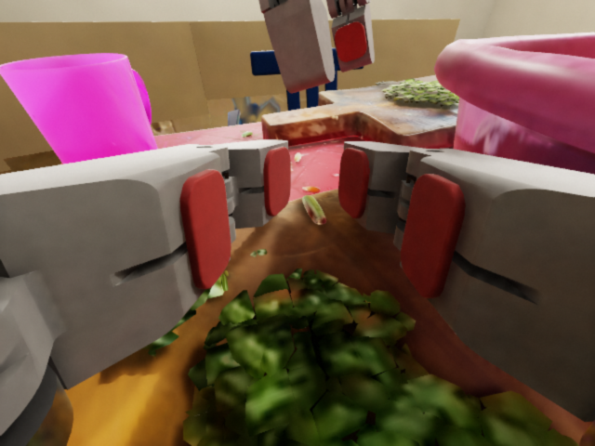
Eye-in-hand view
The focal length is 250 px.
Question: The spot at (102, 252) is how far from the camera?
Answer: 4.5 cm

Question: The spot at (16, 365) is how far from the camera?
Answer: 3.2 cm

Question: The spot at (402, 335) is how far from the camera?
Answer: 8.7 cm

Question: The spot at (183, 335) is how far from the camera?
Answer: 9.4 cm

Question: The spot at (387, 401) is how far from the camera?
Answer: 6.8 cm

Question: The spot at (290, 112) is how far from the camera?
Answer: 33.0 cm

